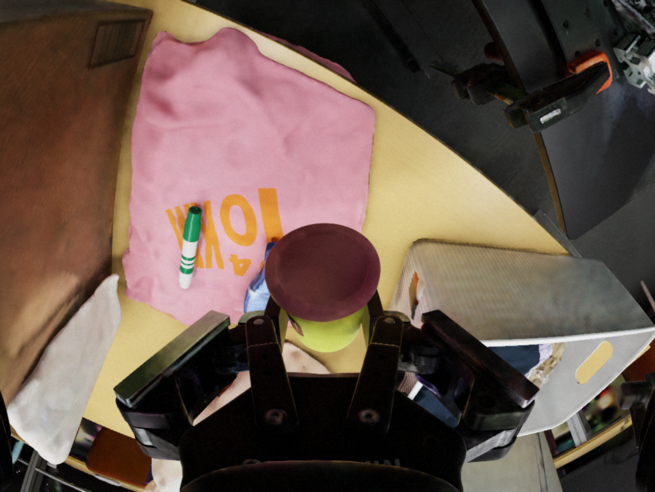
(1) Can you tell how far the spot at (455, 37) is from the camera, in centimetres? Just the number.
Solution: 84.4
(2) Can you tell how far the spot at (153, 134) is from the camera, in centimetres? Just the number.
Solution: 28.0
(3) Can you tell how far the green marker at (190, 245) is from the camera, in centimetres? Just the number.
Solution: 35.1
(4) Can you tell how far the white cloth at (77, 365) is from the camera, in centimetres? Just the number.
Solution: 28.3
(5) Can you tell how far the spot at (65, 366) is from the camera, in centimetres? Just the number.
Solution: 25.6
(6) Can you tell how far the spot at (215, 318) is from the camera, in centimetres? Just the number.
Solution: 13.0
